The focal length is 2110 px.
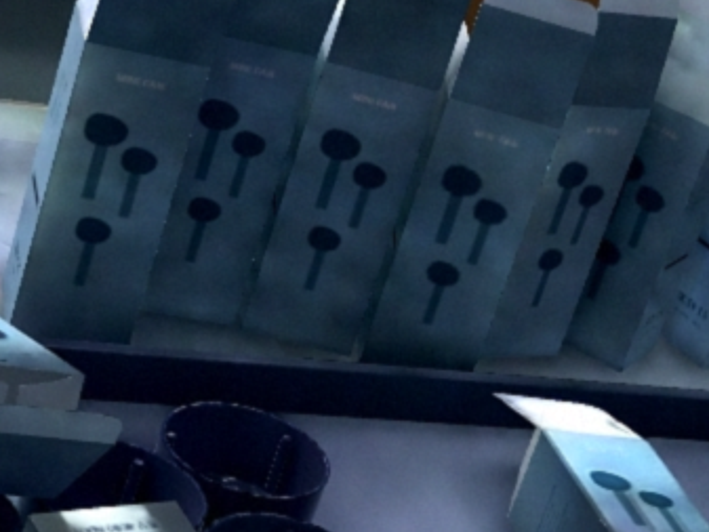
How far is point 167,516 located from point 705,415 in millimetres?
557

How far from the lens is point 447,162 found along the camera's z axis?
1230 mm

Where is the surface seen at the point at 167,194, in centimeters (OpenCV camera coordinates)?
(-10.3, -3.9, 116.7)

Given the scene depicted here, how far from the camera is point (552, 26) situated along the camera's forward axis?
119.7cm

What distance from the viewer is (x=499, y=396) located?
4.014 ft

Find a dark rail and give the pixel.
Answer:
(447, 394)

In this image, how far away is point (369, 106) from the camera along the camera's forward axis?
122.0 centimetres

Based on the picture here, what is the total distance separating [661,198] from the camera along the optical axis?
134.6 cm

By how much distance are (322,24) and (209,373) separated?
208mm

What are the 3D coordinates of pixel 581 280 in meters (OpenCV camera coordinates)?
(0.147, 0.009, 1.359)

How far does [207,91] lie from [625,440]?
30.9 cm

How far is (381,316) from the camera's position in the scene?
127.1 centimetres

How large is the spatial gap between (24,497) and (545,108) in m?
0.40

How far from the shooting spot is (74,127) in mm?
1137

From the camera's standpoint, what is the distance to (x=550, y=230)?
4.324ft
